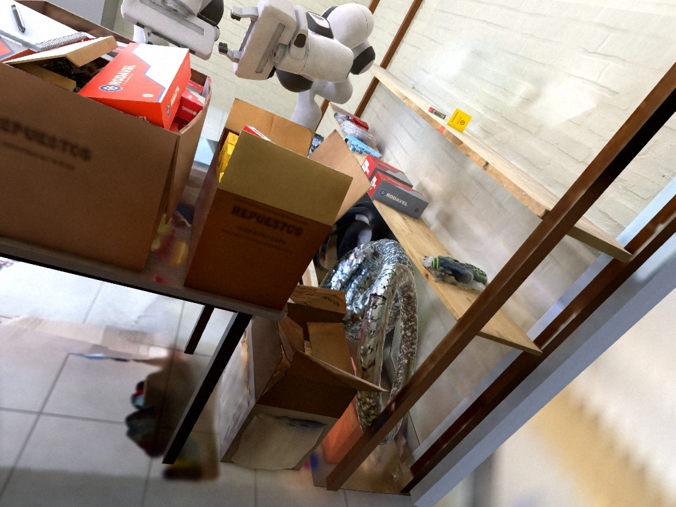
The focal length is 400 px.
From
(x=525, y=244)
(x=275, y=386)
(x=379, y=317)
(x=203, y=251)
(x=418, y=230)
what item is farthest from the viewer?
(x=418, y=230)

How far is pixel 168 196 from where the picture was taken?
2.732ft

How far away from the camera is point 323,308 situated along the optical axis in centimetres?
150.4

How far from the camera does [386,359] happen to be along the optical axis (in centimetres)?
201.7

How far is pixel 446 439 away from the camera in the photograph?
1.421m

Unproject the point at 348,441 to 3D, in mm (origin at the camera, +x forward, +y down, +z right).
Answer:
(1466, 684, 40)

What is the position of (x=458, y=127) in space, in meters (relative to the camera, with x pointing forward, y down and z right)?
(1.617, -0.505, 0.484)

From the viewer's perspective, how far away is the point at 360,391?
4.208 feet

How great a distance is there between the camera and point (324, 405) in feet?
4.165

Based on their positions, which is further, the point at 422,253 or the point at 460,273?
the point at 422,253

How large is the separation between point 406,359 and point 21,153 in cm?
155.5

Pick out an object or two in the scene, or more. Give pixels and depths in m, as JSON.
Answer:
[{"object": "cardboard box", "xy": [234, 242], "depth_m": 0.789}, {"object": "silver wrapped tyre", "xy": [383, 296], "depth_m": 1.350}, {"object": "red grey box", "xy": [415, 208], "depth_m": 1.915}]

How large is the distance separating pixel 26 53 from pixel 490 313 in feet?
3.552

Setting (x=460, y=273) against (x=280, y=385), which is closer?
(x=280, y=385)

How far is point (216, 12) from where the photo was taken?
3.447 feet

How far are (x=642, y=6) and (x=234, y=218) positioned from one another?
5.109 ft

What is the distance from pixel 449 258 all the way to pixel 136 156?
3.289 ft

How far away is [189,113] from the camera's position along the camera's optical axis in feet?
2.680
